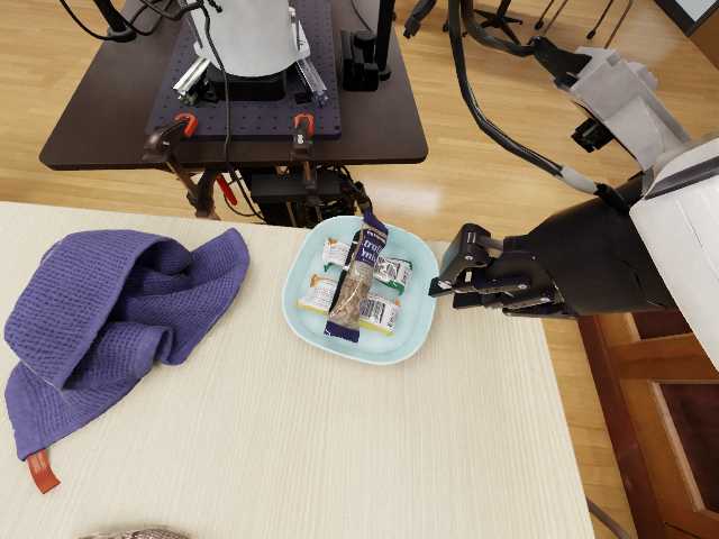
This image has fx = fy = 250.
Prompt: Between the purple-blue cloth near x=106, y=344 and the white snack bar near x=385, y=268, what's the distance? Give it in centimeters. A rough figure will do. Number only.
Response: 30

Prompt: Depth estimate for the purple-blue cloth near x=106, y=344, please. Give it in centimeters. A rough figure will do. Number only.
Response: 24

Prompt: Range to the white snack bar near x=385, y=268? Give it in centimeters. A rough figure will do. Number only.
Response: 32

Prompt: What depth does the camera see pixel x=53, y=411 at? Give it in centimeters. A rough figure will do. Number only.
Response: 26

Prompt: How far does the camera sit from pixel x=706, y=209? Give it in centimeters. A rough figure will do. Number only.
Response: 7

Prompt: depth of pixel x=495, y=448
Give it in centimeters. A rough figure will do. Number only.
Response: 27

